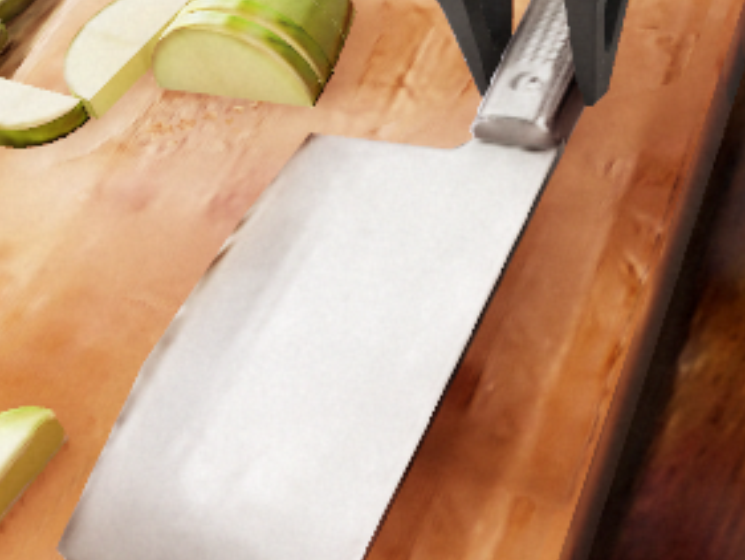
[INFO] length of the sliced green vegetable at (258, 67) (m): 0.05
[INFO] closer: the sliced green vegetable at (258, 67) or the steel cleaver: steel cleaver
